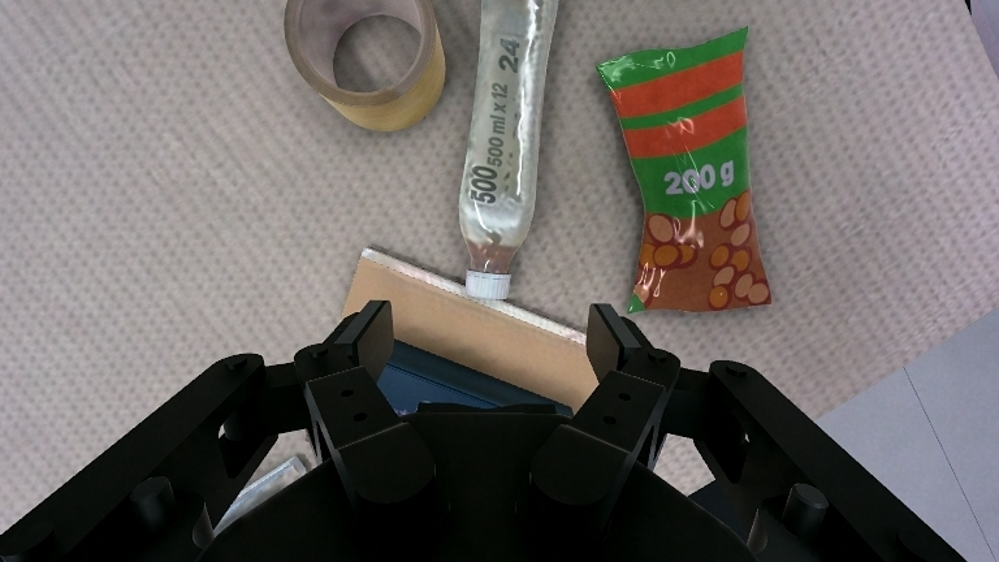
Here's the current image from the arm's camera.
distance from fingertips to the clear plastic bottle at column 497, row 119? Answer in inches.
=> Estimated at 5.8 inches.
Looking down the gripper's axis, how far ahead of the tips is the point at column 429, row 13? Answer in inches.
=> Still 5.2 inches.
Should the arm shift up or down, in the image from its camera, to be aimed at the point at column 429, row 13?
=> Looks like up.
Please state the horizontal and vertical adjustment that aligns the gripper's axis with the point at column 396, row 355. Answer in inches.
=> Needs 2.6 inches left and 2.7 inches down to point at the point at column 396, row 355.
Sideways distance, fingertips to the point at column 429, row 13? Answer in inches.
=> 1.5 inches left to line up with the point at column 429, row 13.
In gripper coordinates, how is the point at column 710, row 43 offset from the fingertips? Answer in inches.
=> 6.0 inches right, 5.2 inches up and 6.9 inches forward from the fingertips.
How much reach is still needed along the approach axis to get level with the point at column 396, row 355? Answer in inches.
=> 3.7 inches more.
